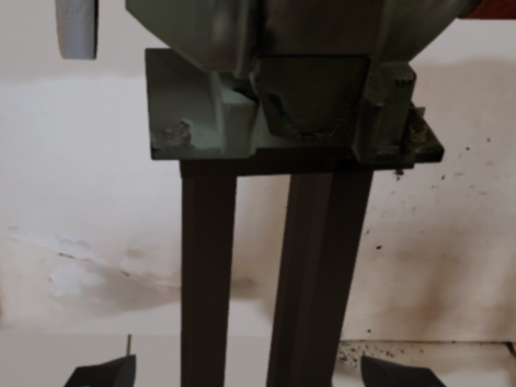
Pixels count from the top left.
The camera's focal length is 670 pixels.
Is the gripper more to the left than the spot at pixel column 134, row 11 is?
no

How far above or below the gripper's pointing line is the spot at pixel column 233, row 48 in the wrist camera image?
That's 128 millimetres up, gripper frame.

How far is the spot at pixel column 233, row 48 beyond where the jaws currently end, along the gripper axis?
164 millimetres more.

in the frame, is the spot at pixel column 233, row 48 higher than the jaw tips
Yes.

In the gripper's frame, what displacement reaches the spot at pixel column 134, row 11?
The gripper should go 61 millimetres left, 151 millimetres up and 172 millimetres forward.

